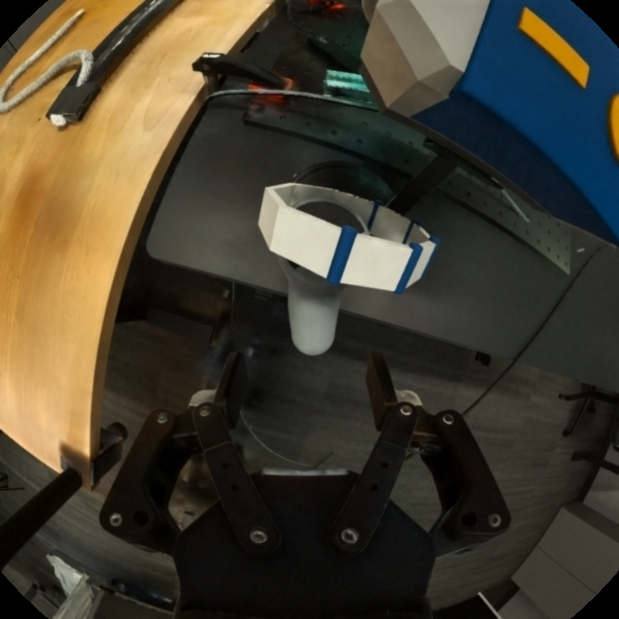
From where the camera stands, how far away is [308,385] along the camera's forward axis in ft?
3.256

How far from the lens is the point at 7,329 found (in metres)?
0.198

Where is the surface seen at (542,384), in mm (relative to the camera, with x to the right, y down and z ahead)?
(1338, 434, 1173)

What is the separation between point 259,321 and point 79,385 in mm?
753

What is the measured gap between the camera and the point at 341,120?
0.746 ft

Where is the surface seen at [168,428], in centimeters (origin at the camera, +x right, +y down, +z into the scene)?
(-5.6, 4.7, 9.5)

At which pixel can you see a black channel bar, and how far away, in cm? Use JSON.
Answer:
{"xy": [77, 104], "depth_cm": 18.7}

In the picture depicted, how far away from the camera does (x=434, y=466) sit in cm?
10.3

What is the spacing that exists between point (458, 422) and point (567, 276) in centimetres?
38.2

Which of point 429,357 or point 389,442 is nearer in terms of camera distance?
point 389,442

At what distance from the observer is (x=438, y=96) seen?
7.1 cm

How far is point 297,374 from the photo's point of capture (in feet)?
3.236

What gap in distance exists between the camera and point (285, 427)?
984 millimetres

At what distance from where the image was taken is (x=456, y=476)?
3.23 inches

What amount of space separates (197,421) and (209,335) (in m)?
0.862

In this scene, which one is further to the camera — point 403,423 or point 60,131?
point 60,131

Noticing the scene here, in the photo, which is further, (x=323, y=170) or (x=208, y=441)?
(x=323, y=170)

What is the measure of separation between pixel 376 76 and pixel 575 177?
99 mm
